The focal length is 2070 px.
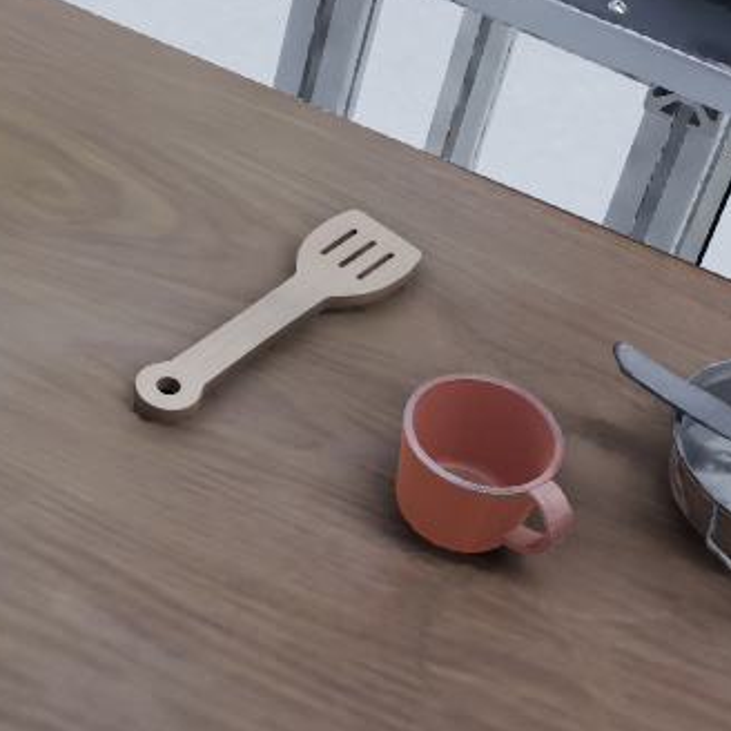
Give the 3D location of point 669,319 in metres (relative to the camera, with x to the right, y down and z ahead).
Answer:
(0.130, -0.020, 0.884)

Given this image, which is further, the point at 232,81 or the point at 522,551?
the point at 232,81

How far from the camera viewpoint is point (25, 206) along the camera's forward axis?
84.8 centimetres

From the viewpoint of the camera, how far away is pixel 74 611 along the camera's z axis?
706 millimetres

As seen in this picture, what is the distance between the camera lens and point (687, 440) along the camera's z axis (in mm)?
827

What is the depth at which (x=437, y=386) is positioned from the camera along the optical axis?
0.761 metres

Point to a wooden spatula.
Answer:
(346,244)

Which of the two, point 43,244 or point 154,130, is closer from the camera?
point 43,244

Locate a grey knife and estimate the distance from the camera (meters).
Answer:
(649, 375), 0.793 meters

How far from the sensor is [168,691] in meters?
0.690

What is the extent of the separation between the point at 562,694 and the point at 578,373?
0.546 ft

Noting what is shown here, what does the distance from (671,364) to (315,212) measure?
0.538 ft

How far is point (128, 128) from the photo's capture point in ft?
2.948

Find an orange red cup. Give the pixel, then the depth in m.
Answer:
(489,482), 0.787 m

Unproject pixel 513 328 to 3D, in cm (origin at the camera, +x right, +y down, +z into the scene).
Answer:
(6.1, -1.5, 85.8)

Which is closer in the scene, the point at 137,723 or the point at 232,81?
the point at 137,723

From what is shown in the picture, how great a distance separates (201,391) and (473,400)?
102 millimetres

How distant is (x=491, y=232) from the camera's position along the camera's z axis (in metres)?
0.900

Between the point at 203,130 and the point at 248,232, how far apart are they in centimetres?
6.8

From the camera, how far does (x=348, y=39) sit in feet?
3.482
